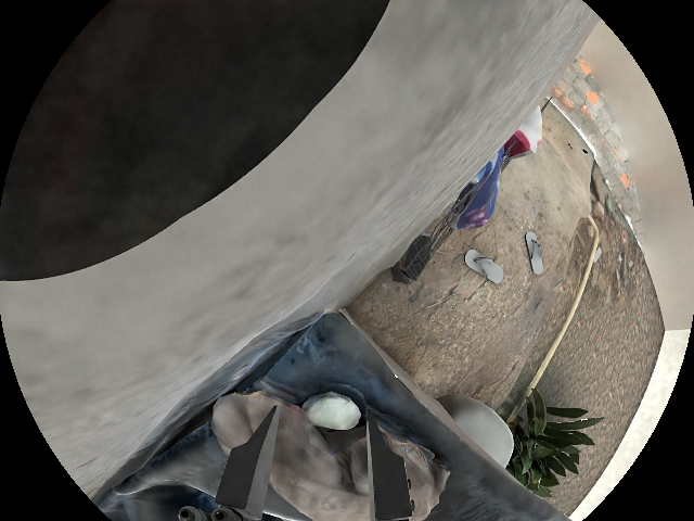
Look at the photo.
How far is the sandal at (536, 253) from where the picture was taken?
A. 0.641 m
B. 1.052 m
B.
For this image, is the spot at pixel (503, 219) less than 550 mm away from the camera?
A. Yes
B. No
B.
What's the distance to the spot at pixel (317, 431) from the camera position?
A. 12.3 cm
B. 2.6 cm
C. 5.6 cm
A.
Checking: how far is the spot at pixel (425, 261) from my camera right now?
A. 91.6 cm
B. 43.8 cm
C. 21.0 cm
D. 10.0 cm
A.
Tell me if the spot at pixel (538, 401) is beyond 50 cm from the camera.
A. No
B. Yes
B.
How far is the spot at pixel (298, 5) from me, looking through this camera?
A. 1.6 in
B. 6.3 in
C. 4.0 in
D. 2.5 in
D.
